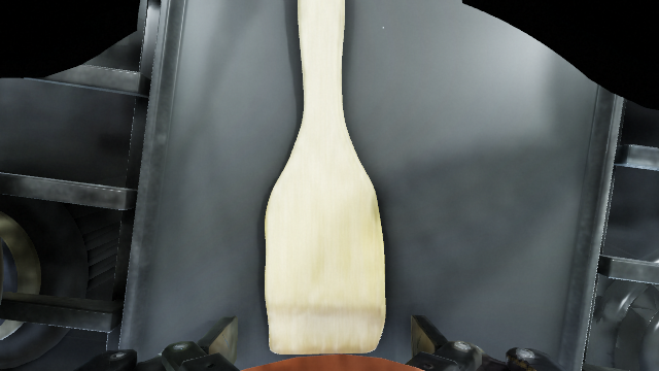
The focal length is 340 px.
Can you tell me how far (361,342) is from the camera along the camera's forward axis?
0.170 meters

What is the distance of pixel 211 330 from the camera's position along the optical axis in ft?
0.469

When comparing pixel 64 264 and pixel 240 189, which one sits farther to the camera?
pixel 64 264

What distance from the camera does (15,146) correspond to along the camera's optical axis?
0.224 m

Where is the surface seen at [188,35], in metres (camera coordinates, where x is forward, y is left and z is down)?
(0.169, 0.070, -0.075)

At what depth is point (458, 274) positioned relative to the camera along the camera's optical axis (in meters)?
0.174

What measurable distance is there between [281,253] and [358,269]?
3.9cm

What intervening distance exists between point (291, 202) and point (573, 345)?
0.159 meters

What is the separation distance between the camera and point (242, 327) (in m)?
0.173

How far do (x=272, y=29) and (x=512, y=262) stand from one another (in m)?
0.170

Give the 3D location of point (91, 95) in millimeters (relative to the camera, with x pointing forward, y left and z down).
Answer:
(224, 158, -60)

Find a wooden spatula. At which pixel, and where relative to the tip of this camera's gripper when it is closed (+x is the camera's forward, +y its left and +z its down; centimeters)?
[314, 270], offset (-0.7, 0.5, -3.2)

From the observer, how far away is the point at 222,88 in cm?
17.0

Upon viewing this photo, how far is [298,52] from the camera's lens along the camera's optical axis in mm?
170

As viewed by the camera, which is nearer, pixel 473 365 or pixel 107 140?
pixel 473 365

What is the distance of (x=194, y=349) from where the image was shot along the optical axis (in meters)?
0.115

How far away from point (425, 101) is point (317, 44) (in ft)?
0.199

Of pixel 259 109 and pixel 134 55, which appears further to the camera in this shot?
pixel 134 55
